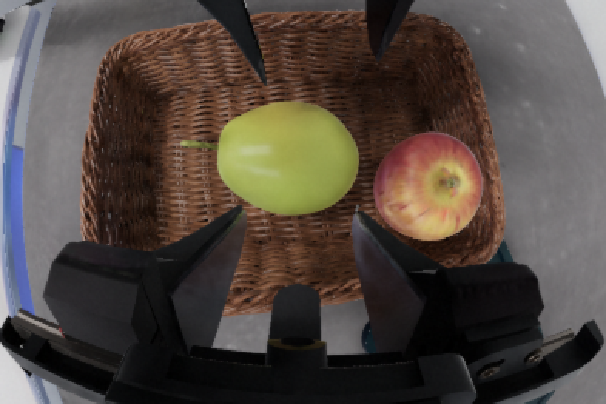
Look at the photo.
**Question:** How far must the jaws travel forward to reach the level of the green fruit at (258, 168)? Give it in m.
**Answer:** 0.029m

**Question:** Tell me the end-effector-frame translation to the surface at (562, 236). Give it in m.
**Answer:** 0.293m to the right, 0.100m down, 0.089m forward

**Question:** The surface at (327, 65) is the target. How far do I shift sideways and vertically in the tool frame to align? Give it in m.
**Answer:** 0.021m to the right, 0.060m up

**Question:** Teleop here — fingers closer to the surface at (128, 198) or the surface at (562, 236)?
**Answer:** The surface at (128, 198)

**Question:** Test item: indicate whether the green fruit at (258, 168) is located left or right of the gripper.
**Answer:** Left

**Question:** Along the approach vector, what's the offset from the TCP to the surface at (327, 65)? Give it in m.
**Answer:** 0.135m

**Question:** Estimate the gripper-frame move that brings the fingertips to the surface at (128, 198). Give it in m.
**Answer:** 0.123m to the left, 0.018m down, 0.052m forward

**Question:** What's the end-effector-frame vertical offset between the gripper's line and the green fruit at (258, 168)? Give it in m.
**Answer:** 0.014m up

